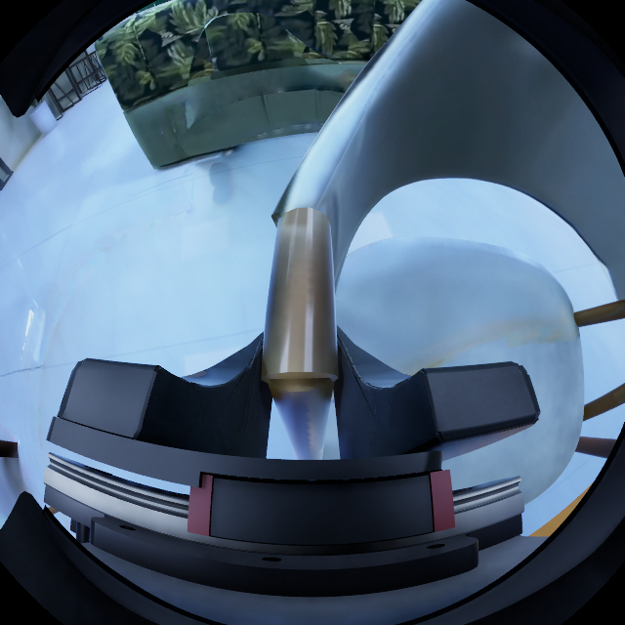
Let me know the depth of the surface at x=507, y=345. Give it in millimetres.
approximately 305mm

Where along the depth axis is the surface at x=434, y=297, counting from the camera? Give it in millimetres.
approximately 336mm

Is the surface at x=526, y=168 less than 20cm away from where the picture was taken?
no

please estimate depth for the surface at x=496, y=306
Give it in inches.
approximately 12.8in

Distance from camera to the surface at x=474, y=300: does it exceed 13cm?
yes

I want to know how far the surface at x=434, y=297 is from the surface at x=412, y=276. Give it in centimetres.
approximately 4.0cm

